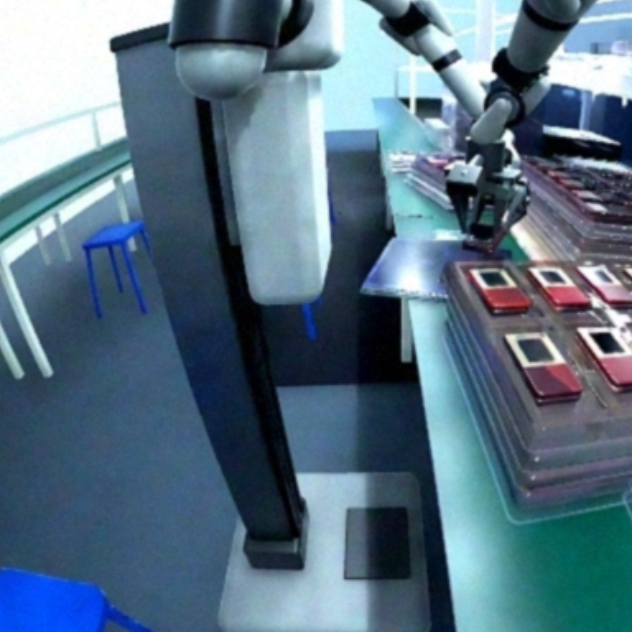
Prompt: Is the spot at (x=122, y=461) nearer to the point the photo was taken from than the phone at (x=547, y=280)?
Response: No.

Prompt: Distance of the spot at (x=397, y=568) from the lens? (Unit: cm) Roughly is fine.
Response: 89

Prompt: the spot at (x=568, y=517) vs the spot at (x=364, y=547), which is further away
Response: spot at (x=364, y=547)

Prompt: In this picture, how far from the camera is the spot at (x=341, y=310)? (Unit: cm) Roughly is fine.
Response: 229

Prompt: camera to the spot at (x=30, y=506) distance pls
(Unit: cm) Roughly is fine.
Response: 138

